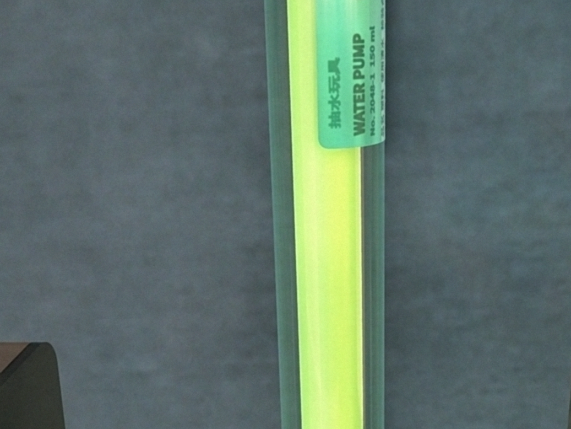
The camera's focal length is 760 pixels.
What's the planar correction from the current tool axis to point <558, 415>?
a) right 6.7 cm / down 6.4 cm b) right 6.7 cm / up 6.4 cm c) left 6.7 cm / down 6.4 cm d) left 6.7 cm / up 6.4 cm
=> a
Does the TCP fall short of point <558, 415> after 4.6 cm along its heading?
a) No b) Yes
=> b
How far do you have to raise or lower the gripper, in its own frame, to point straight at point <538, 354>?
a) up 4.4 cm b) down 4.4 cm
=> b
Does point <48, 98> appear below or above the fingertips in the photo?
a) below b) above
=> b
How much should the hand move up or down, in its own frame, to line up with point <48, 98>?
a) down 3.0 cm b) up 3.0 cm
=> b
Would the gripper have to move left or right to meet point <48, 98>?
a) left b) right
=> a
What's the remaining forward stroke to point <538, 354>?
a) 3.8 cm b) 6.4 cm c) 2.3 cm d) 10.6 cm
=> d
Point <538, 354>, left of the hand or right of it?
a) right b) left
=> a
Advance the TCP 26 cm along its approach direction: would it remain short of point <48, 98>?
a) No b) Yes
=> a
